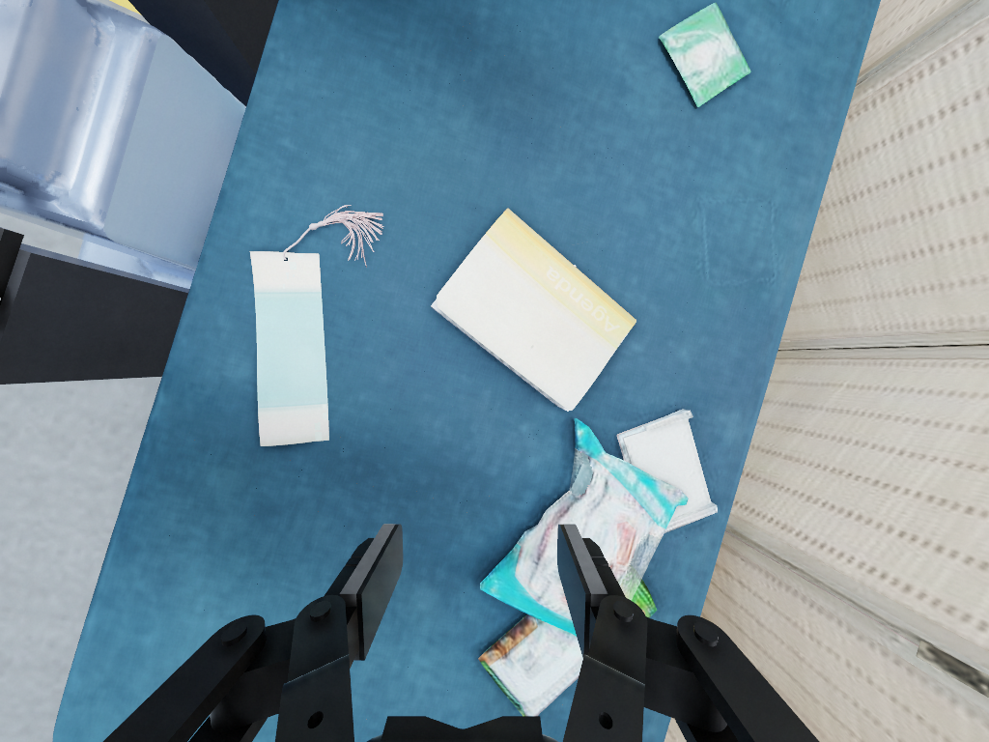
Sideways, where's the light blue bookmark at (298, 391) compared to the fingertips? Reply in plain English. The side-to-side move that centers the gripper on the light blue bookmark is 209 millimetres to the left.
Which of these is nearer to the robot's fingertips: the point at (543, 643) or the point at (533, 388)? Reply in plain English. From the fingertips, the nearer of the point at (543, 643) and the point at (533, 388) is the point at (533, 388).
does the tool need to go right to center on the point at (283, 613) nope
Question for the scene: gripper goes 290 millimetres ahead in its facing direction — is the light blue bookmark still beyond it? nope
How far must you still advance to be level with the point at (283, 613)? Reply in plain English. For the fingertips to be even with the point at (283, 613), the arm must advance 189 millimetres.
